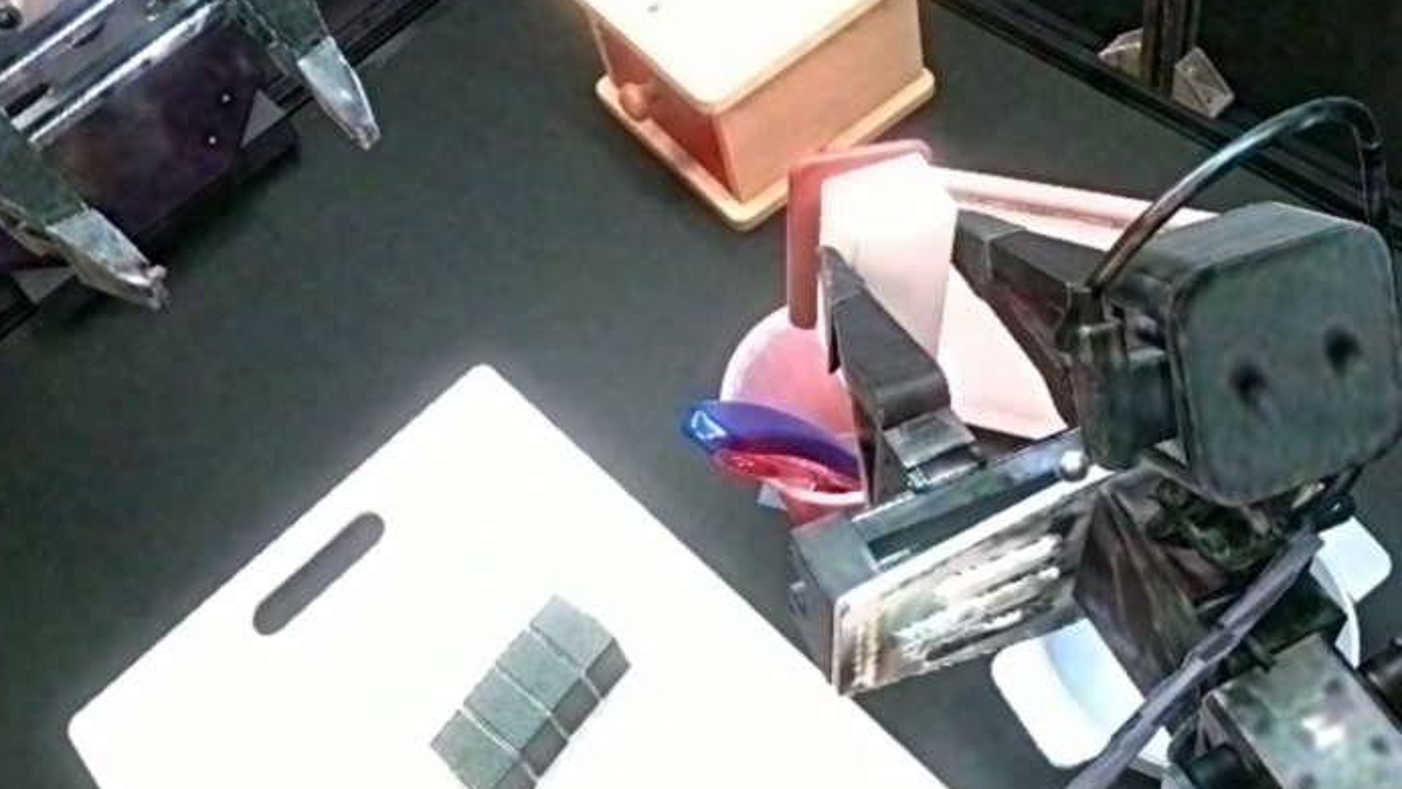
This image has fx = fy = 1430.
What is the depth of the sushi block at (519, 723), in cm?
63.6
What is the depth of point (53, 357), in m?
0.85
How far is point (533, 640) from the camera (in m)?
0.63
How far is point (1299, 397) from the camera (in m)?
0.26
